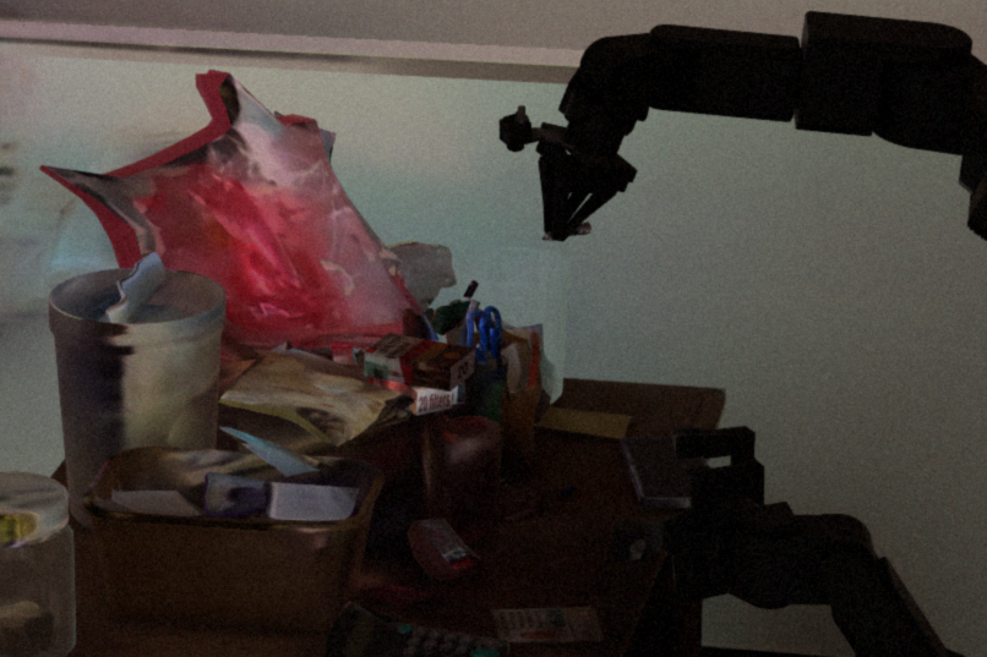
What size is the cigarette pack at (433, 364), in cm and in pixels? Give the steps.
True size ≈ 10.5 cm
Edge pixels: (365, 352), (473, 372)
Size in pixels = √((473 - 365)² + (372 - 352)²) = 110 px
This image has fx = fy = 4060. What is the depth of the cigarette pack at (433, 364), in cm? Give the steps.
Distance = focal length · true size / size in pixels = 4060 · 10.5 / 110 = 387.5 cm
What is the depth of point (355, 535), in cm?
359.8
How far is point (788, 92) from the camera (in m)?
4.054
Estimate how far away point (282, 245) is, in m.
3.975
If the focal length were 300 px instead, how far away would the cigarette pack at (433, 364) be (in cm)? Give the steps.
Distance = focal length · true size / size in pixels = 300 · 10.5 / 110 = 28.6 cm
